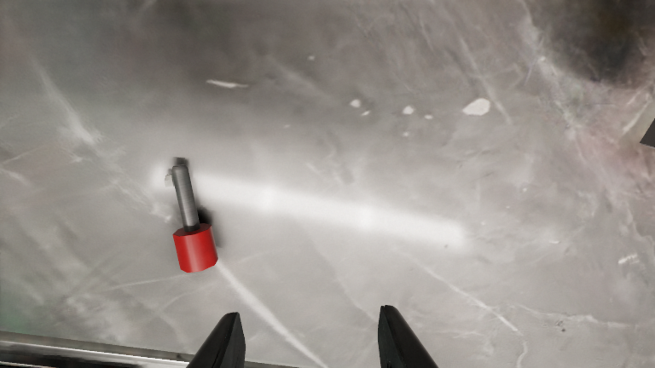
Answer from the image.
Along the approach direction, how far is the red faceted cylinder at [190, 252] past the fingertips?
a) 2 centimeters b) 1 centimeter c) 7 centimeters d) 3 centimeters
Answer: c)
Measure the sideways offset of the red faceted cylinder from the jaws.
a) 6 centimeters to the left b) 6 centimeters to the right
Answer: a)
whats the distance to point [210, 11] from the gripper fingers
a) 14 centimeters b) 10 centimeters c) 7 centimeters
Answer: a)
Find the left/right offset of point [595, 32] relative to the tips of the gripper.
a) 14 centimeters to the right b) 14 centimeters to the left
Answer: a)
How much approach distance remains between the fingertips and point [550, 127]?
a) 17 centimeters b) 7 centimeters c) 11 centimeters d) 26 centimeters
Answer: c)
Give the horizontal offset in the image from the fingertips to point [550, 127].
a) 13 centimeters to the right b) 13 centimeters to the left
Answer: a)
